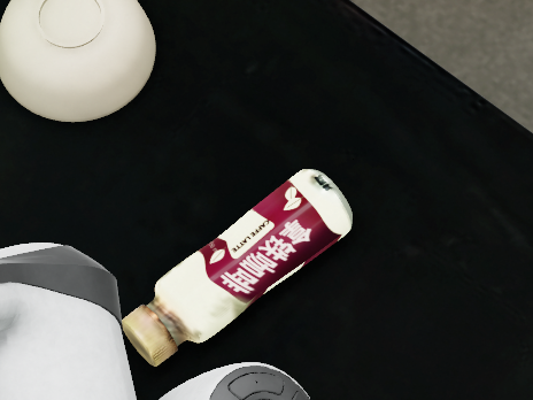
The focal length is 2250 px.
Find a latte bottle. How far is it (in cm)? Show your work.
Position in the image: (302, 215)
Endpoints: (163, 324), (339, 189)
Size in the image = sqrt((339 - 163)^2 + (324 - 189)^2) = 222 px
True size ≈ 15.5 cm
Distance from the camera = focal length * true size / size in the image = 2250 * 15.5 / 222 = 157.1 cm
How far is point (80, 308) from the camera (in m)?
1.151
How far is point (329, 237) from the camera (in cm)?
156.7
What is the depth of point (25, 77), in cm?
161.5
